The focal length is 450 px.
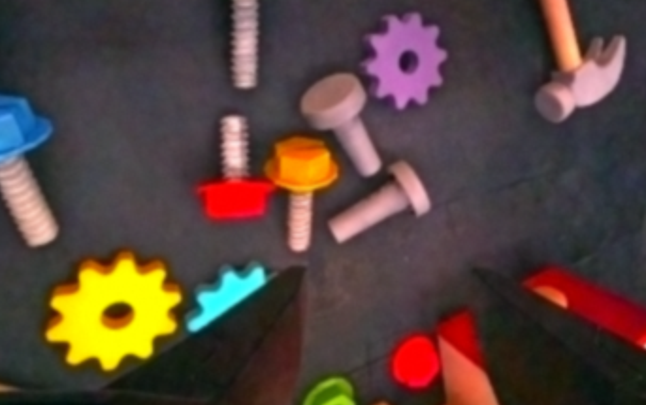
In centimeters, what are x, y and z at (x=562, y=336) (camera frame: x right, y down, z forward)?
(3.8, 2.1, 6.9)

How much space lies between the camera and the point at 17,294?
0.707ft

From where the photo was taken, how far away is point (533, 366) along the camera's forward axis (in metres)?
0.075

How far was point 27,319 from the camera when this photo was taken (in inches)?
8.66

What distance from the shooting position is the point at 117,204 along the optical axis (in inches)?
8.60

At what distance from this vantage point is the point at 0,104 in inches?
6.81

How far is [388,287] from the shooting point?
0.295m

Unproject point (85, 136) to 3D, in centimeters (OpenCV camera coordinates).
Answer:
(-9.9, -3.0, 20.5)

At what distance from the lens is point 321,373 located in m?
0.294

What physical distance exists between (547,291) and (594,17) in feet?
0.656

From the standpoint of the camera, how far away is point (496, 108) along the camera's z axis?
287 millimetres

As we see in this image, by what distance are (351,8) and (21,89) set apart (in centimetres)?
15.2

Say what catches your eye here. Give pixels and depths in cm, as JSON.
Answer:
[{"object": "hammer", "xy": [567, 93], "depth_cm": 27.4}, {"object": "nail", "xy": [345, 102], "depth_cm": 20.8}]

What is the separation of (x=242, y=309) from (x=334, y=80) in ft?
0.542
